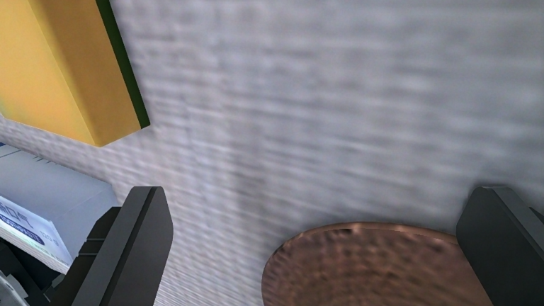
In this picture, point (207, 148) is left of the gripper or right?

left

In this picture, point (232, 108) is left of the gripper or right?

left

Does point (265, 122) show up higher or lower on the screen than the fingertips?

higher

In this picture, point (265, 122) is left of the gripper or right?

left

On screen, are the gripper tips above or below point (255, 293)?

above

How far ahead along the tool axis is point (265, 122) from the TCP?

0.03 m

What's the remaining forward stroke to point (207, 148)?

0.04 m

